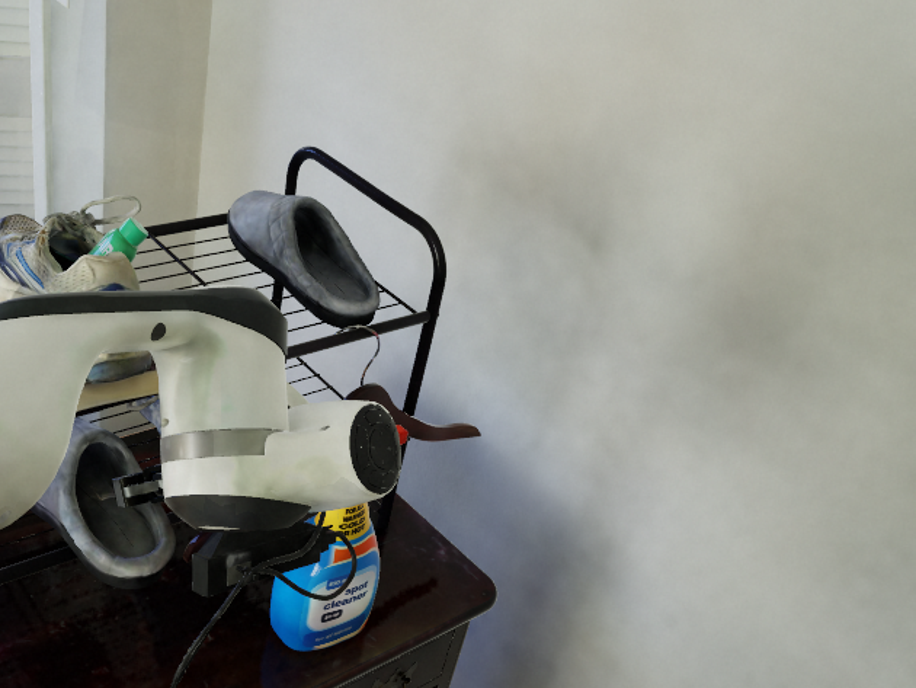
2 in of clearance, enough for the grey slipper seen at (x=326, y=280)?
No.
